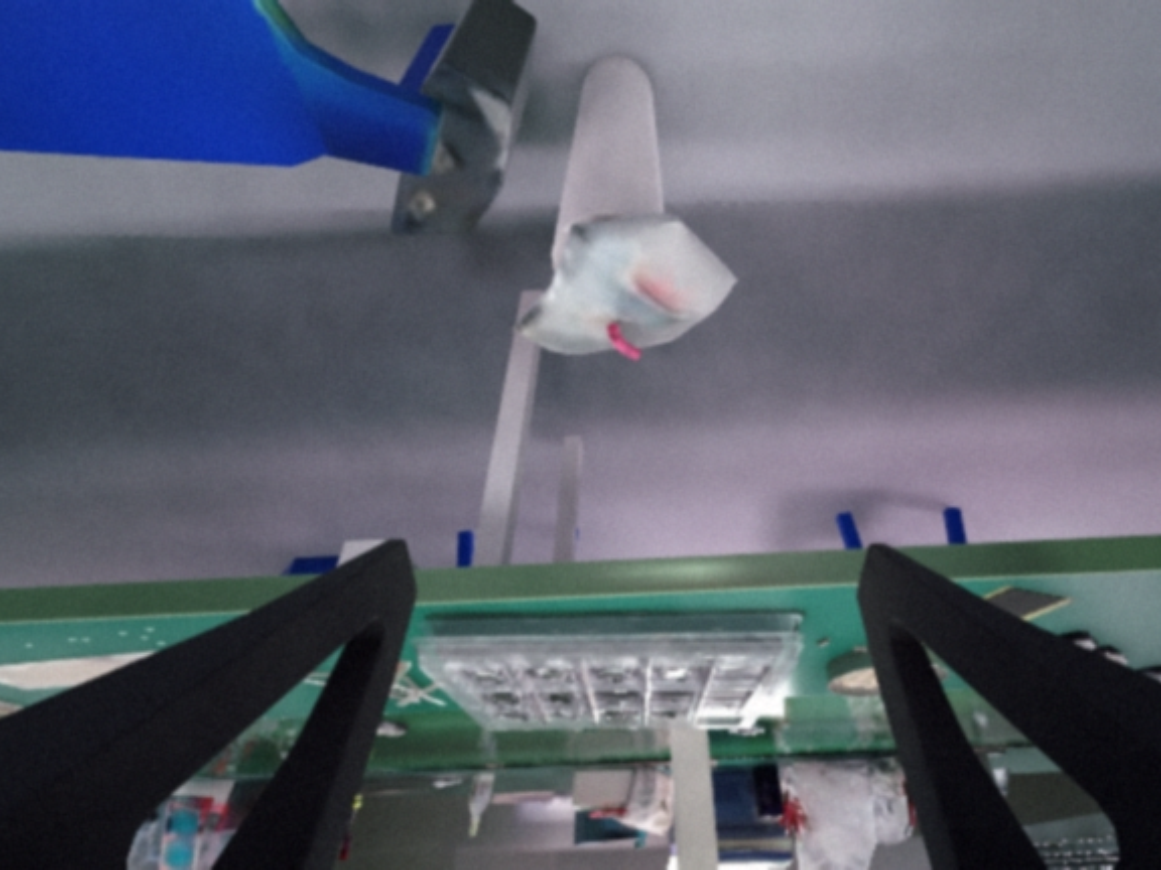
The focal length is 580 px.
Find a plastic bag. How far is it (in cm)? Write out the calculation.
Pixel: (658, 299)
Opposite edges: (540, 296), (725, 267)
Size in pixels = sqrt((725 - 540)^2 + (296 - 267)^2) = 187 px
Real size ≈ 18.8 cm
Distance = focal length * real size / size in pixels = 580 * 18.8 / 187 = 58.3 cm
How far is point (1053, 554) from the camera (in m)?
0.44
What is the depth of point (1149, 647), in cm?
57.8
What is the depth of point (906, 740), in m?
0.10
